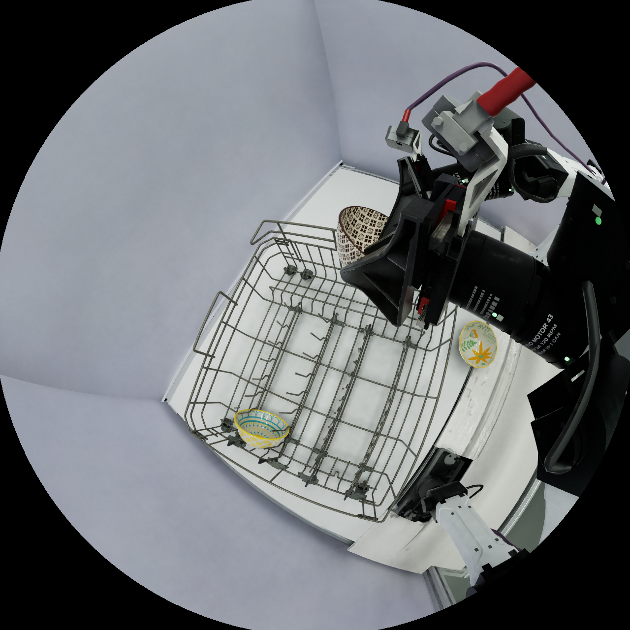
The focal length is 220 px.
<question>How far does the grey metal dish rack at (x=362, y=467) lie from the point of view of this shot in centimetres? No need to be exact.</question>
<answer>40 cm</answer>
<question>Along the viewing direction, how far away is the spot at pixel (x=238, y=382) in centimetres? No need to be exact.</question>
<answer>53 cm</answer>
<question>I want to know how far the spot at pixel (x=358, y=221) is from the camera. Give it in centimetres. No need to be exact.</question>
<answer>26 cm</answer>
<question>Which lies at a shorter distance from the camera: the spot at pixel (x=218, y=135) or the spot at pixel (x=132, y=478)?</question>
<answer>the spot at pixel (x=132, y=478)</answer>
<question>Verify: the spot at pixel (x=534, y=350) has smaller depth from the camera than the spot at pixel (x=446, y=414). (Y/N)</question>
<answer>Y</answer>
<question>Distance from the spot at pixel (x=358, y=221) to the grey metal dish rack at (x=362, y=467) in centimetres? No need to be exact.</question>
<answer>47 cm</answer>
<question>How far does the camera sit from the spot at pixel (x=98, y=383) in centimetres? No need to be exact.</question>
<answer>35 cm</answer>
